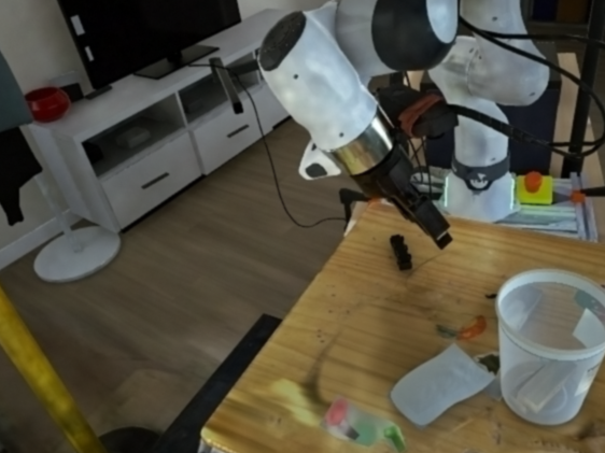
Jaw opening for the white translucent plastic container near <552, 322> (centimeters)? No need to be exact. Just the number.
11
how long is the thing, the white translucent plastic container near <552, 322>
Give it in centimeters. No need to be exact. Just the number.
16
How far away does the white translucent plastic container near <552, 322> sit from the point where this was shot (centimeters)? No need to be exact. Just the number.
61
The pale curved rectangular sheet — real length (centimeters)? No need to be exact. Just the number.
11
Work out how far the black toy vehicle is from the camera's viewpoint. Give it in centimeters. No need to be exact. Just the number.
80
Estimate the real-world distance between the white translucent plastic container near <552, 322> and the pale curved rectangular sheet near <451, 372>. Give it in centimeters. No need to be exact. Just the number.
13
